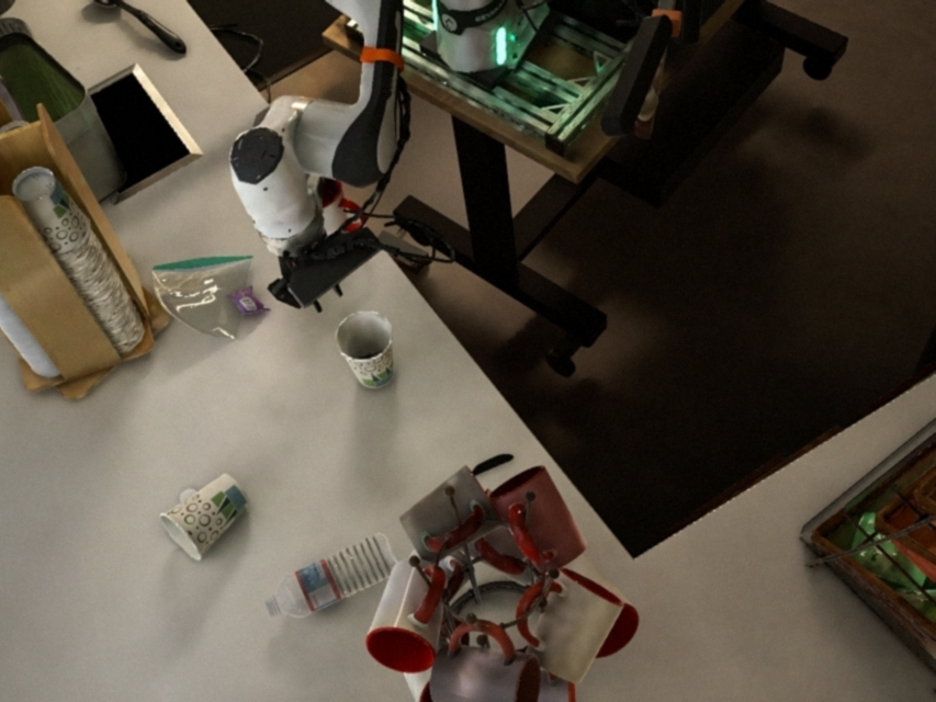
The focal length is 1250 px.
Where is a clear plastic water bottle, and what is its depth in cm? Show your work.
Position in the image: (346, 567)
Opposite edges: (267, 608), (392, 550)
Size in the image = √((392 - 267)² + (608 - 550)²) = 138 px
True size ≈ 19.3 cm
Depth = focal length · true size / size in the image = 1250 · 19.3 / 138 = 174.8 cm
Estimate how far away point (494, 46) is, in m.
2.20
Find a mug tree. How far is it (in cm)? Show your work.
Position in the image: (506, 530)
Opposite edges: (387, 667), (585, 541)
Size in the image = √((585 - 387)² + (667 - 541)²) = 235 px
True size ≈ 28.2 cm
Depth = focal length · true size / size in the image = 1250 · 28.2 / 235 = 150.0 cm
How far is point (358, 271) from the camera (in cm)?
208.1
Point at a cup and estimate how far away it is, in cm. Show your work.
Position in the image: (200, 517)
Opposite edges: (175, 541), (235, 481)
Size in the image = √((235 - 175)² + (541 - 481)²) = 85 px
True size ≈ 13.2 cm
Depth = focal length · true size / size in the image = 1250 · 13.2 / 85 = 194.1 cm
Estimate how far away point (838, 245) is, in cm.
297.1
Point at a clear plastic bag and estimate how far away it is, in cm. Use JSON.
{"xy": [193, 294], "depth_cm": 205.6}
